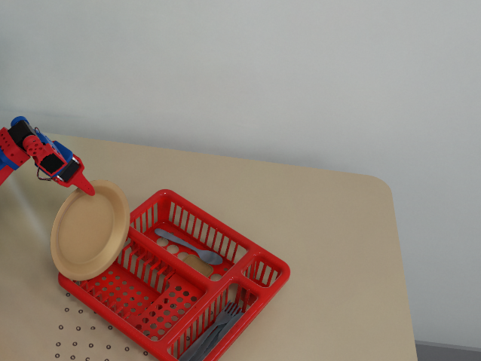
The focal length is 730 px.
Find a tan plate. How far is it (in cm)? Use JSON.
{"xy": [95, 240], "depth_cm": 120.6}
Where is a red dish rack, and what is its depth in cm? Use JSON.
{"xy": [196, 276], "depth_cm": 119.1}
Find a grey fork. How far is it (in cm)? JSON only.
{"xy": [199, 342], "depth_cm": 115.9}
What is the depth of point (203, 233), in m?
1.36
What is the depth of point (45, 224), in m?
1.32
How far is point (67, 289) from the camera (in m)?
1.15
